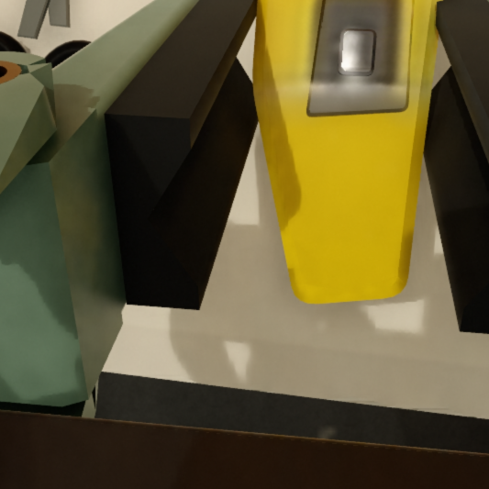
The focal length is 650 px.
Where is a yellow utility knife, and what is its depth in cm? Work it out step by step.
Position in the image: (352, 202)
Edge pixels: (254, 44), (435, 55)
Size in the image = √((435 − 254)² + (55 − 44)²) = 181 px
Physical size ≈ 2.6 cm
Depth = focal length × physical size ÷ size in the image = 650 × 2.6 ÷ 181 = 9.3 cm
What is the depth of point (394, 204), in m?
0.093
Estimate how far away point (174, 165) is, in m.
0.058
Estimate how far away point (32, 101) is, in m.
0.045
